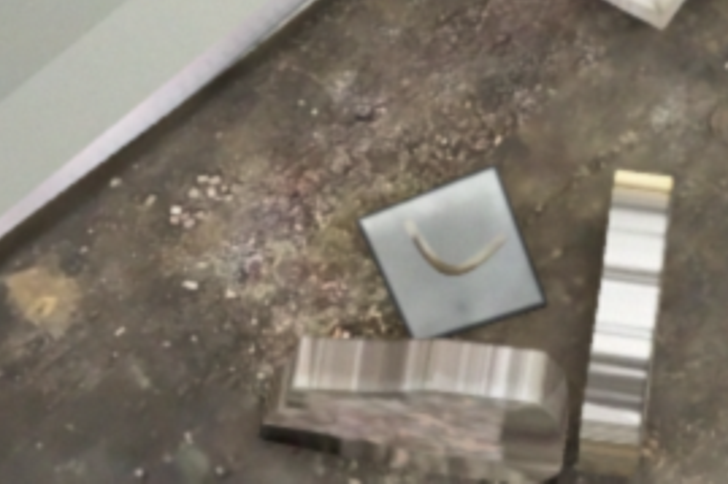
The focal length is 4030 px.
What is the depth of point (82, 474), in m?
1.06
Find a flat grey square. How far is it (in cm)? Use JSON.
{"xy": [477, 196], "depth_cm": 108.4}
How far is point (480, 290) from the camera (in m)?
1.07
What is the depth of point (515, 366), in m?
1.00
